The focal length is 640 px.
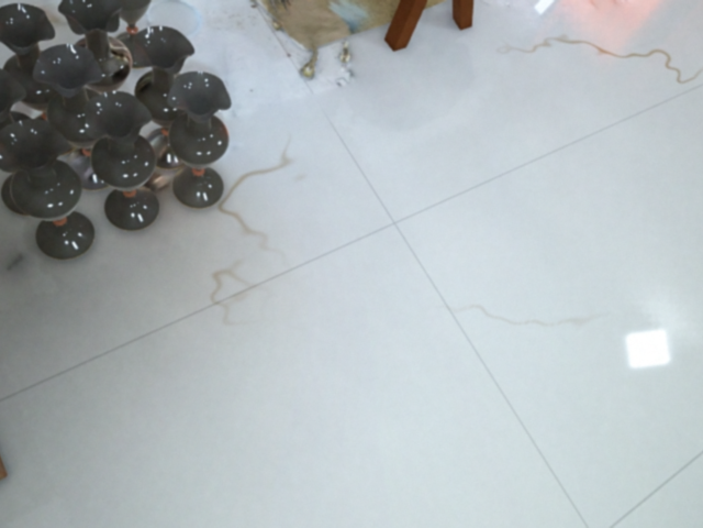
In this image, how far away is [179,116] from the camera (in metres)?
0.930

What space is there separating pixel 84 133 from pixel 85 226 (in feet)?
0.513

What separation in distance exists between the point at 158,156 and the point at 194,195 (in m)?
0.093

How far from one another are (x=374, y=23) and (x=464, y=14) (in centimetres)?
19.2

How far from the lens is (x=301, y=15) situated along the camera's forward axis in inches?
49.89

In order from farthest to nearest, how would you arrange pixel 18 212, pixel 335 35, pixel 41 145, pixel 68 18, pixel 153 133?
pixel 335 35, pixel 153 133, pixel 18 212, pixel 68 18, pixel 41 145

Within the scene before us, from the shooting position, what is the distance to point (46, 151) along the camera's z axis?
0.797 m

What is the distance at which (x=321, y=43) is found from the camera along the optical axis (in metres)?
1.250

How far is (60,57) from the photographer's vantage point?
2.747 ft

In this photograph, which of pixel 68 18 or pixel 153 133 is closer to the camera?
pixel 68 18

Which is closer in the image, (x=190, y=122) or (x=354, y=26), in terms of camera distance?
(x=190, y=122)

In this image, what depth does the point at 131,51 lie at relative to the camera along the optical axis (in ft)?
3.673

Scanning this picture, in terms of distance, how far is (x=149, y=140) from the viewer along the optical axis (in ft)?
3.481

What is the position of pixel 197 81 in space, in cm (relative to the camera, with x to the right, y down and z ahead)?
(-21.0, -24.6, 86.5)

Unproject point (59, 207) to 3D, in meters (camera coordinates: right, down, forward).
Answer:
(-0.381, -0.074, 0.836)

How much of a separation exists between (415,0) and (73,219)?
2.424 ft

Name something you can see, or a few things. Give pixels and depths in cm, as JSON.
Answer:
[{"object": "standing vase", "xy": [193, 140], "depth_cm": 90.9}]

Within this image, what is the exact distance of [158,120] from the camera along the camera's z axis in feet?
3.095
